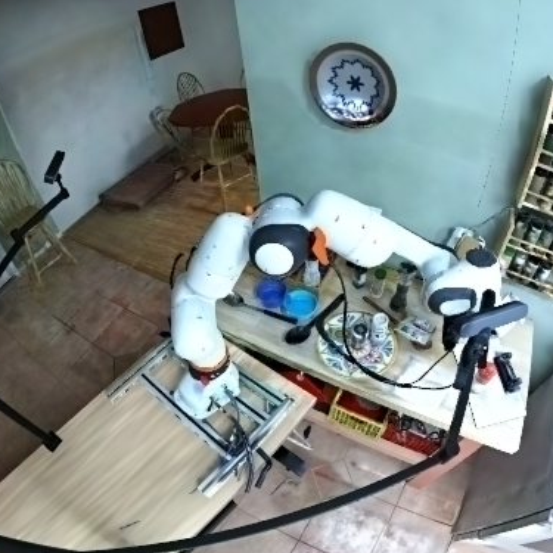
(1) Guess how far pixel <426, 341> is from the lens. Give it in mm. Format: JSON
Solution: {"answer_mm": 1102}
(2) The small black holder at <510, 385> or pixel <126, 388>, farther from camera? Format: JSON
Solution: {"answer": "pixel <126, 388>"}
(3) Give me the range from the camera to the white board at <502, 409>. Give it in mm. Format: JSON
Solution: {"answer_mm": 949}
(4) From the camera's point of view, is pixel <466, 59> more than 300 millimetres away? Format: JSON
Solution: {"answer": true}
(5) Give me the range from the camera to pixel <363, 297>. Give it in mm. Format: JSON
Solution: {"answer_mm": 1291}
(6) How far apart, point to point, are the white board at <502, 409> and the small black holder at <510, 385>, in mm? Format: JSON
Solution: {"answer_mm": 78}
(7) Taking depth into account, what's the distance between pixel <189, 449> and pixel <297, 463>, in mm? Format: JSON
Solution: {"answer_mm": 851}
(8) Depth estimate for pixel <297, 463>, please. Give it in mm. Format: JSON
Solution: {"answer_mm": 1651}
